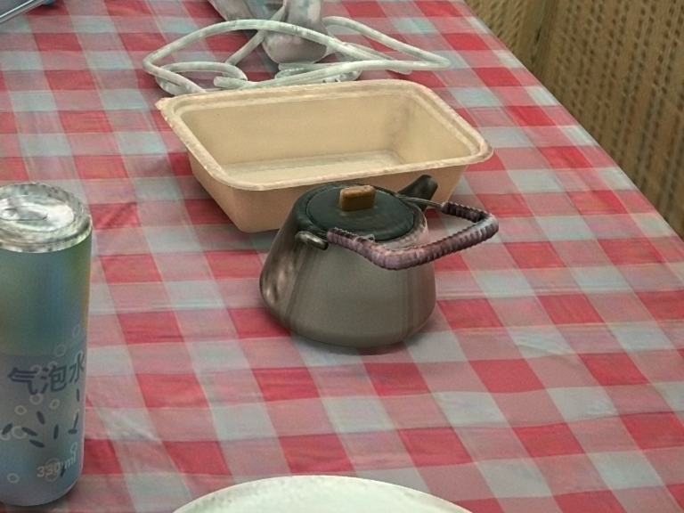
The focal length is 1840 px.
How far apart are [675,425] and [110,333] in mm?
310

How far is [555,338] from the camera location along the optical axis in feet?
3.44

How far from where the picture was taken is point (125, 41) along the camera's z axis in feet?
4.37

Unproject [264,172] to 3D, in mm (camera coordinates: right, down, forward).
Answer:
(-50, -54, 1172)

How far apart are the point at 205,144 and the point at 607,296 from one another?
27.1 cm

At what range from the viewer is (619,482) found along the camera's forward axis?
3.079 feet

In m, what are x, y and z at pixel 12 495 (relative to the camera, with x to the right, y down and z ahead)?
(-0.154, 0.112, 0.857)

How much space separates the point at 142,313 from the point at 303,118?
0.723 ft

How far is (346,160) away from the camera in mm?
1202

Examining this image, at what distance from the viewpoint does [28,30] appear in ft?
4.36

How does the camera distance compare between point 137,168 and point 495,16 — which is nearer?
point 137,168

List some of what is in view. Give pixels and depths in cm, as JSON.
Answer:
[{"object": "dark grey teapot", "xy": [398, 291], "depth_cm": 100.4}, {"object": "white handheld appliance", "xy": [299, 20], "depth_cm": 128.5}]

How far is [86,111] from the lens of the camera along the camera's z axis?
48.33 inches

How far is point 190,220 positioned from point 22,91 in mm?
197

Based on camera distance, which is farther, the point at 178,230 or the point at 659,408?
the point at 178,230

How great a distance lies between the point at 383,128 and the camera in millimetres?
1211

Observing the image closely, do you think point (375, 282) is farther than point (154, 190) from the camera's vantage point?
No

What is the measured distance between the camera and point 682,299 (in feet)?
3.62
